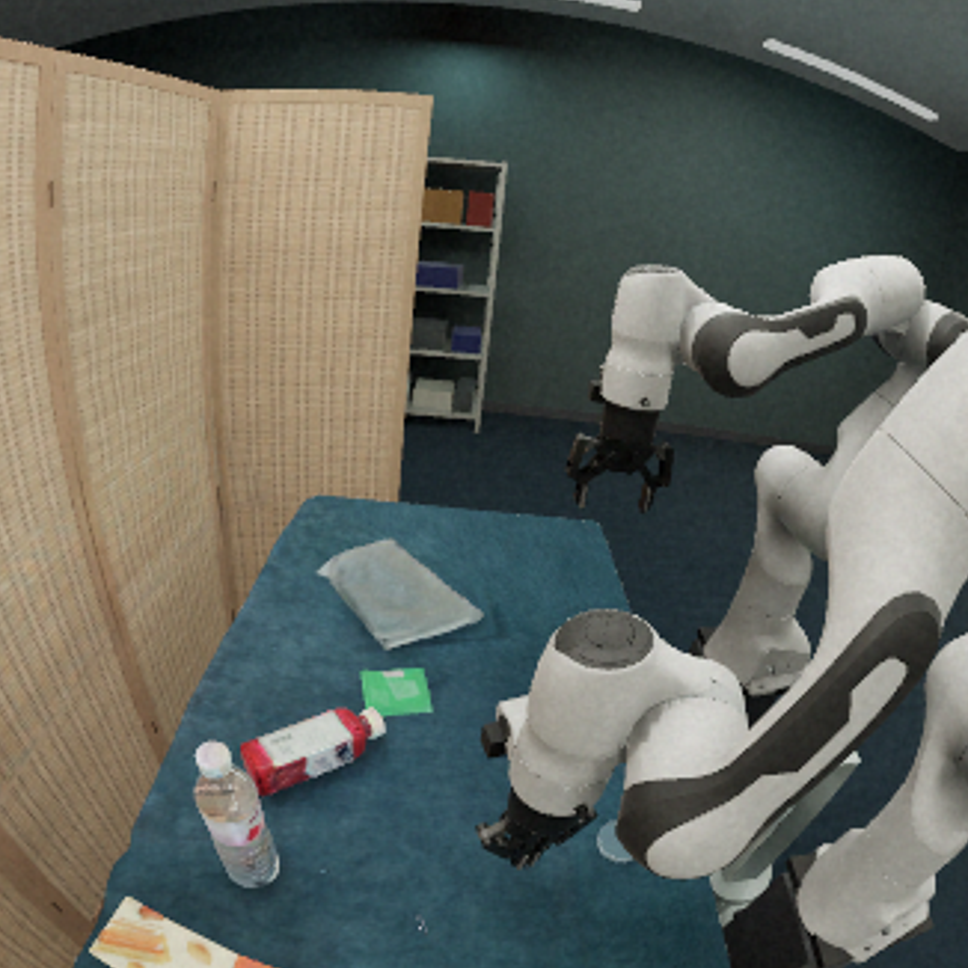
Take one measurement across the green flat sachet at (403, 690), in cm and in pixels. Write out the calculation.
Physical size ≈ 9.4 cm
Edges: (365, 694), (427, 689)
Size in the image = √((427 − 365)² + (694 − 689)²) = 62 px
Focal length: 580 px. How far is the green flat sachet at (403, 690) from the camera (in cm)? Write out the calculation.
Distance from the camera = focal length × physical size / size in the image = 580 × 9.4 / 62 = 87.9 cm
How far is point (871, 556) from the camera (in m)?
0.259
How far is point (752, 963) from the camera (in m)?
0.514
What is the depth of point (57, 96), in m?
0.622
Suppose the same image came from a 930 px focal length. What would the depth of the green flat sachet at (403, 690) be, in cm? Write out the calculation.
Distance from the camera = focal length × physical size / size in the image = 930 × 9.4 / 62 = 141.0 cm
